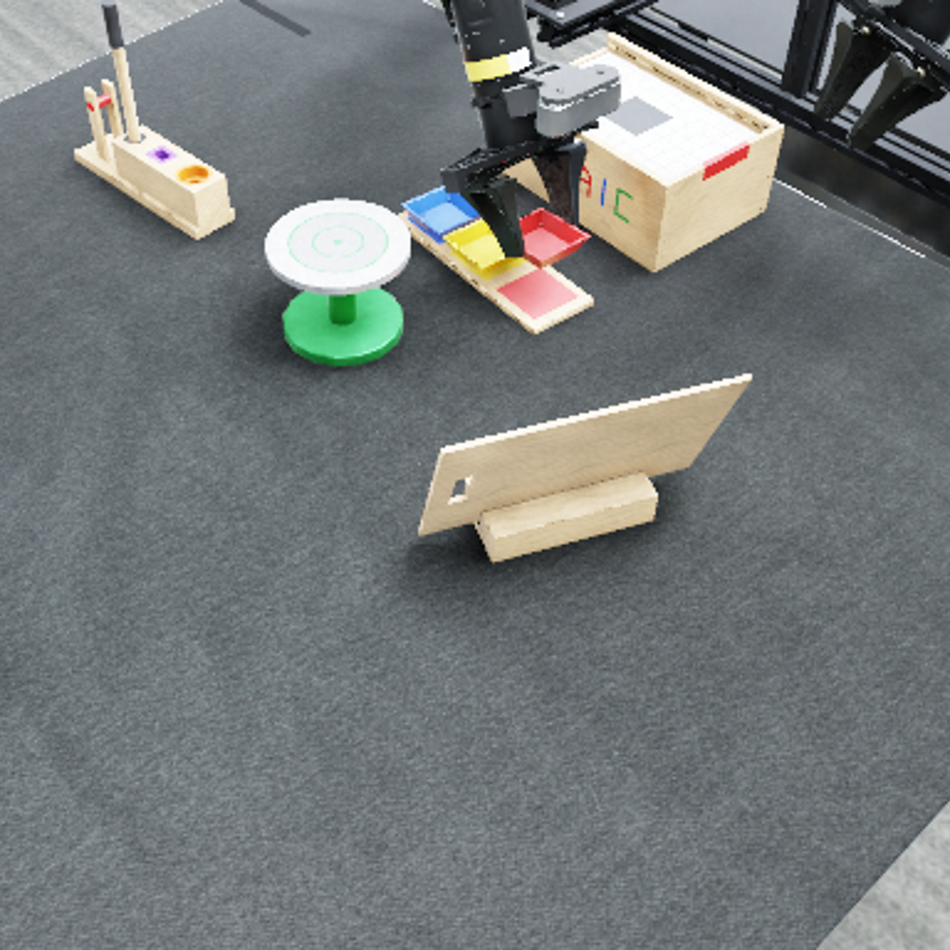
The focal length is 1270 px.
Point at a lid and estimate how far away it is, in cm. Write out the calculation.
Location: (679, 421)
Endpoints: (428, 492), (722, 419)
Apparent size = sqrt((722 - 428)^2 + (492 - 419)^2) = 303 px
Actual size: about 22.1 cm
Depth = focal length * actual size / apparent size = 1270 * 22.1 / 303 = 92.6 cm
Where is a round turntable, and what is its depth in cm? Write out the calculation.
Location: (332, 248)
Endpoints: (337, 201), (337, 365)
Apparent size = 365 - 201 = 164 px
Actual size: about 14.1 cm
Depth = focal length * actual size / apparent size = 1270 * 14.1 / 164 = 109.2 cm
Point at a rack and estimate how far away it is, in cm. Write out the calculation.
Location: (152, 184)
Endpoints: (128, 192), (170, 141)
Apparent size = sqrt((170 - 128)^2 + (192 - 141)^2) = 66 px
Actual size: about 6.7 cm
Depth = focal length * actual size / apparent size = 1270 * 6.7 / 66 = 128.9 cm
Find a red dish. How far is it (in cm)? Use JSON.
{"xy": [562, 238], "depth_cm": 111.0}
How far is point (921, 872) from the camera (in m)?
1.558
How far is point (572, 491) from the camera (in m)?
0.944
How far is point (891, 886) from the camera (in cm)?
154.5
